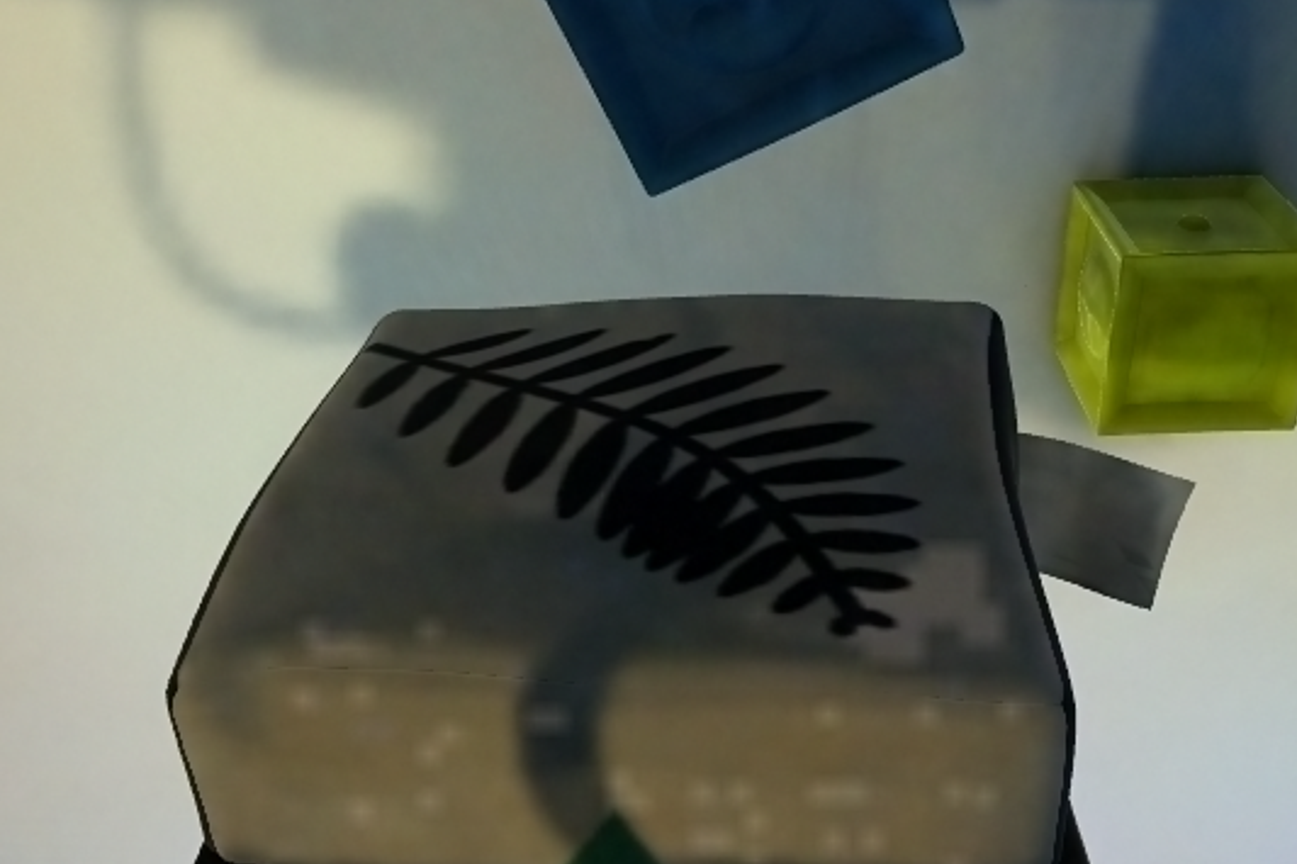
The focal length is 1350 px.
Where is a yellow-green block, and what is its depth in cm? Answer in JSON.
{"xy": [1234, 305], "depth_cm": 35.1}
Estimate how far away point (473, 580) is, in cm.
11.9
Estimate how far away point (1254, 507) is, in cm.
44.6
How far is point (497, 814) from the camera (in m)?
0.116
